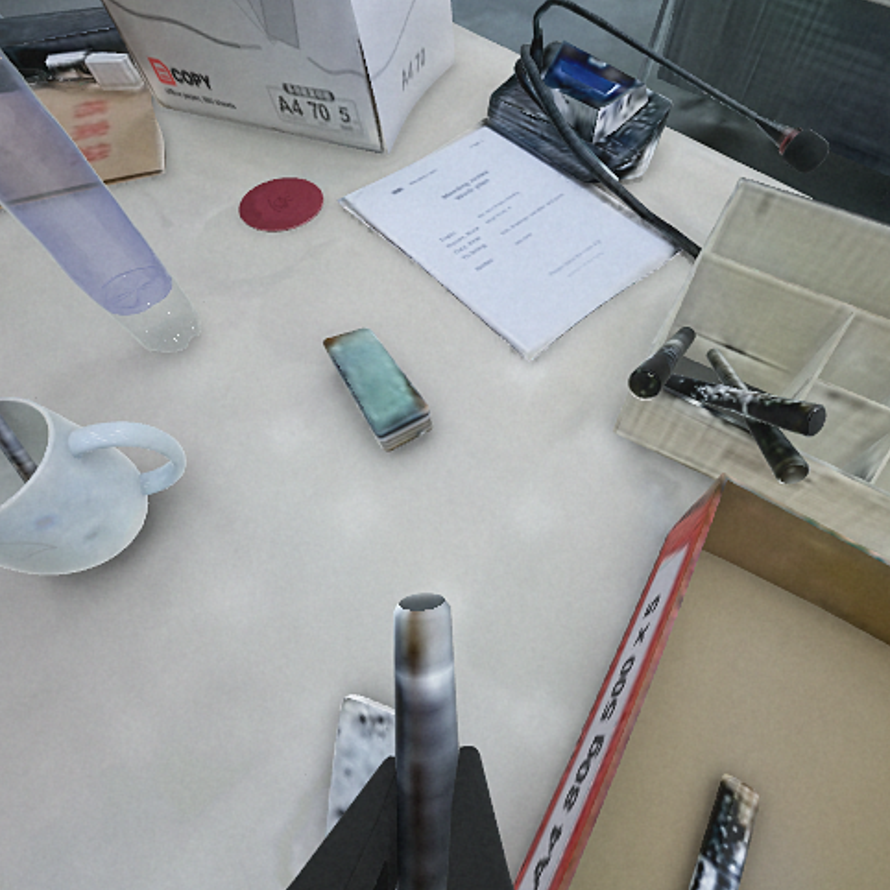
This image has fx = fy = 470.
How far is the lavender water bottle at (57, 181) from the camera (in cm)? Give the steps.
Actual span ≈ 6.0 cm
Endpoints: (16, 222), (84, 155)
Span in pixels = sqrt((84 - 16)^2 + (222 - 155)^2) = 95 px
Distance = focal length * actual span / span in pixels = 470 * 6.0 / 95 = 29.7 cm
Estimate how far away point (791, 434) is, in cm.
35.1
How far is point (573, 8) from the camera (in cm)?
48.5
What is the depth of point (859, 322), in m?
0.316
